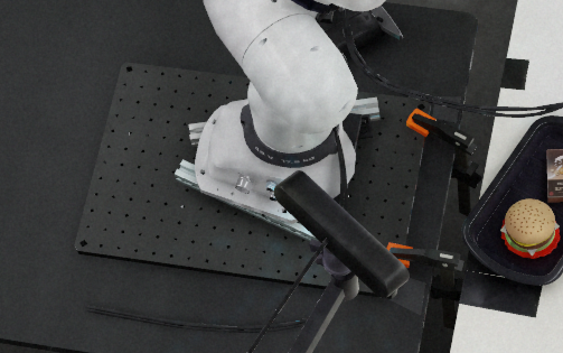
Query: Quick one: depth of the small brown food box at (557,182) in metres?
Result: 2.7
Query: What's the range from the camera to the toy hamburger at (538,229) in metres?
Result: 2.6
Query: Depth ordering question: the spot at pixel (452,323) in front of the spot at pixel (274,35) relative to the camera? Reply YES or NO.
Result: NO
Query: The small brown food box at (557,182) to the spot at pixel (30,72), how far in metres?
Result: 0.8
Query: Using depth, how far is the toy hamburger at (538,229) from the spot at pixel (452,323) in metres?
Result: 0.3
Query: How far would I have to move to get from the spot at pixel (115,123) to the spot at pixel (524,137) in a straight line in metres?
Result: 0.6
Query: At what distance from the camera does the spot at pixel (30,72) appear in metres?
Result: 2.9
